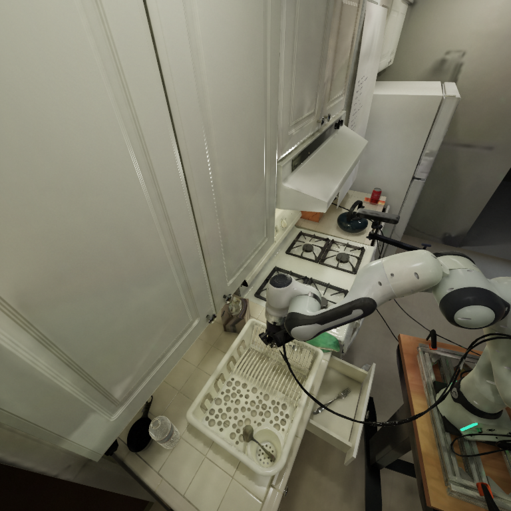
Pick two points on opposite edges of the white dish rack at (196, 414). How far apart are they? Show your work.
Actual size ≈ 34.2 cm
Edge pixels: (215, 368), (298, 424)
Size in the image = √((298 - 215)² + (424 - 368)²) = 100 px
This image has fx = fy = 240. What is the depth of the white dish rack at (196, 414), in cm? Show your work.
Distance = focal length × actual size / size in the image = 240 × 34.2 / 100 = 82.1 cm
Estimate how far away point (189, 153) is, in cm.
41.7
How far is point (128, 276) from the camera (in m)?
0.39
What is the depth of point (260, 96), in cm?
55.1
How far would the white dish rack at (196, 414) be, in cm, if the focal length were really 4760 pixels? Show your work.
Distance = focal length × actual size / size in the image = 4760 × 34.2 / 100 = 1627.9 cm
